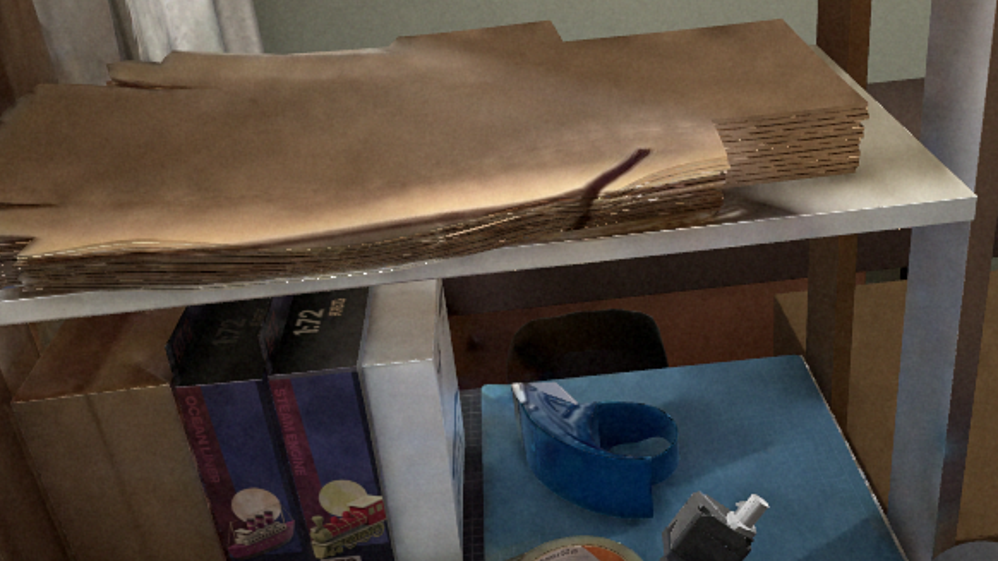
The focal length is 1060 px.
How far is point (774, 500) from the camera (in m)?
0.83
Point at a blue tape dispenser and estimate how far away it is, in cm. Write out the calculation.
Position in the image: (553, 452)
Endpoints: (576, 504), (600, 401)
Span in pixels = √((600 − 576)² + (504 − 401)²) = 106 px
True span ≈ 8.8 cm
Distance = focal length × true span ÷ span in pixels = 1060 × 8.8 ÷ 106 = 88.0 cm
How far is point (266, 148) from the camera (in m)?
0.65
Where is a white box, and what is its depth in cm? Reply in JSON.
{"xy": [427, 441], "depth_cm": 74.1}
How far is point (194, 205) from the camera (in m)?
0.58
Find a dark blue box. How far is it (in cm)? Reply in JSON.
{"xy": [319, 438], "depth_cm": 71.9}
